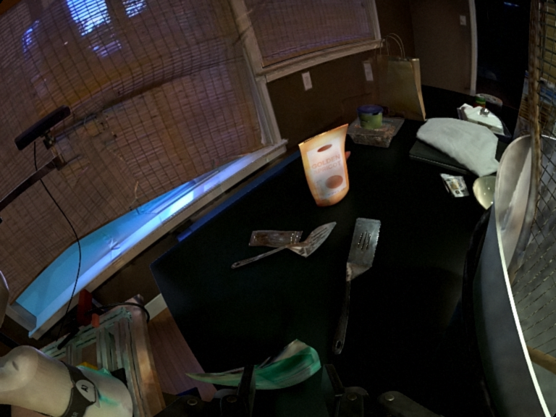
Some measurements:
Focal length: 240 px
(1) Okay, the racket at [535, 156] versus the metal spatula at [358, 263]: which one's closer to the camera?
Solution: The closer one is the racket.
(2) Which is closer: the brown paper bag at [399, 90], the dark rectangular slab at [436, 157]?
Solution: It looks like the dark rectangular slab is nearer.
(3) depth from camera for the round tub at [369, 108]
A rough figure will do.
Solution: 73 centimetres or so.
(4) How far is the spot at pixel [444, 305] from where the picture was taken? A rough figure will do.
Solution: Somewhere near 34 centimetres.
